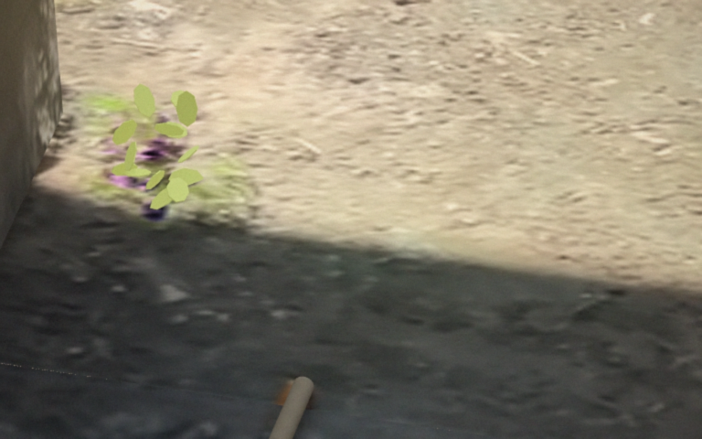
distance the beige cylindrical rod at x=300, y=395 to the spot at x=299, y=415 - 9mm
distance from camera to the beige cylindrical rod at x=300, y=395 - 813mm
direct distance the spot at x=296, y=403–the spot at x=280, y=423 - 13mm
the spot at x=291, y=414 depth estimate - 804mm
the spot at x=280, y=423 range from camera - 799mm
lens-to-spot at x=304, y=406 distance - 812mm
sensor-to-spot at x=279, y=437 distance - 792mm
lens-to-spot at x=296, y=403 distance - 809mm
